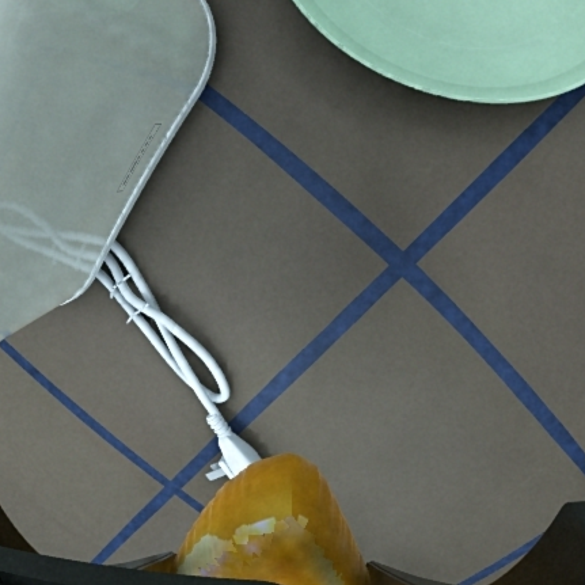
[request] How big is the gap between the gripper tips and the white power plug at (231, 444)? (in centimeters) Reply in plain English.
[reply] Distance from the fingertips to the white power plug at (231, 444): 16.6 cm.
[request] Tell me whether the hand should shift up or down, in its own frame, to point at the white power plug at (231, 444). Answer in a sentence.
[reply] For pointing at the white power plug at (231, 444), the required vertical shift in the end effector's frame is down.
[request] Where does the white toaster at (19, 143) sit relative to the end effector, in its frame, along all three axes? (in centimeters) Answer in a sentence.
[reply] To bring the fingertips to the white toaster at (19, 143), the gripper must move 8.2 cm to the left, 13.7 cm up and 4.2 cm forward.
